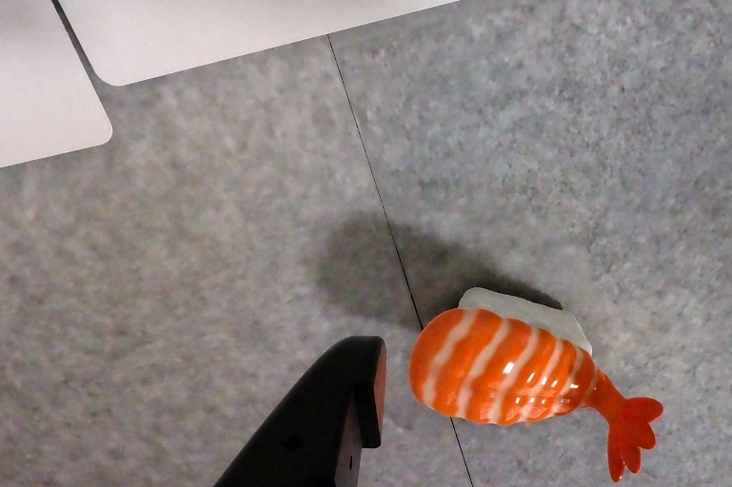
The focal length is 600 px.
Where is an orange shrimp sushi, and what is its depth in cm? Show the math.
Pixel: (493, 337)
Edge pixels: (422, 330), (652, 421)
Apparent span = √((652 − 422)² + (421 − 330)²) = 247 px
Actual span ≈ 4.4 cm
Depth = focal length × actual span / apparent span = 600 × 4.4 / 247 = 10.7 cm
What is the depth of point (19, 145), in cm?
10.1
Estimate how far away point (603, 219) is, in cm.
12.2
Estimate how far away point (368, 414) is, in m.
0.06
